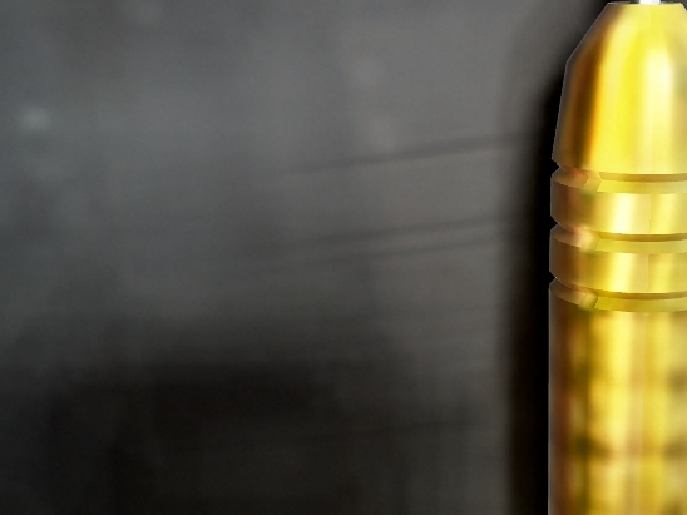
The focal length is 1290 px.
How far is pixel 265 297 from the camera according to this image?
0.289 feet

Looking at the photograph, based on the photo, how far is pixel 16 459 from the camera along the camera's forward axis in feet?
0.303

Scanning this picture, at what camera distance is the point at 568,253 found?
0.077m

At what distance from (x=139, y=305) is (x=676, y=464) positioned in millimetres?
37

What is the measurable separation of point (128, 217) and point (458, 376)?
0.081 ft

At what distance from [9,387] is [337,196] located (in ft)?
0.087

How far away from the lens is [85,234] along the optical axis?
0.289 feet

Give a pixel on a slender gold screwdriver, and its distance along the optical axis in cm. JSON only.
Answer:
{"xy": [651, 198], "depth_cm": 7.3}

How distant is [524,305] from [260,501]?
2.3 cm

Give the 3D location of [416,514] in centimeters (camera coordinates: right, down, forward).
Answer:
(0.5, 1.8, 9.1)

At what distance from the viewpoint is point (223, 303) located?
0.290 ft

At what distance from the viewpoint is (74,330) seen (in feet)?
0.295

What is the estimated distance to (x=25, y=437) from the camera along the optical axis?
9.2 cm

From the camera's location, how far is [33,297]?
8.9 centimetres

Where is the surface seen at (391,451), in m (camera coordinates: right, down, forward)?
(0.003, 0.014, 0.090)
